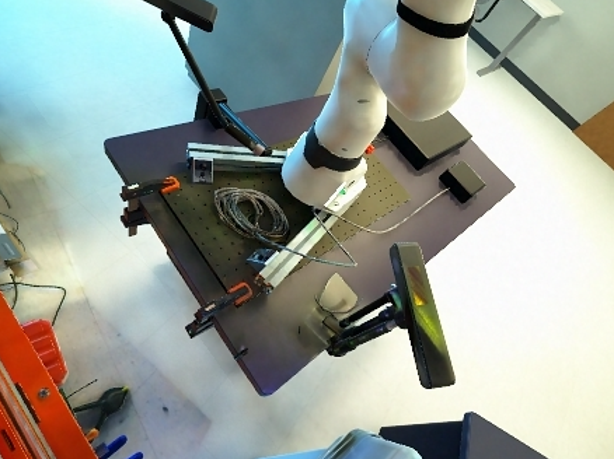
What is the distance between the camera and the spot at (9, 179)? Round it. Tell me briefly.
Maybe 129 centimetres.
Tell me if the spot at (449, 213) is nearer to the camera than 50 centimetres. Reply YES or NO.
NO.
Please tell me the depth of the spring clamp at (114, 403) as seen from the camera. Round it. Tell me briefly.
Estimated at 104 centimetres.
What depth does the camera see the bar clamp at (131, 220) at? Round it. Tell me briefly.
Roughly 68 centimetres from the viewpoint.
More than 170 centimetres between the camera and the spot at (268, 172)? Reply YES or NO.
NO.
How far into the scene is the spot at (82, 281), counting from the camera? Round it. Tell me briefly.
I'd estimate 121 centimetres.
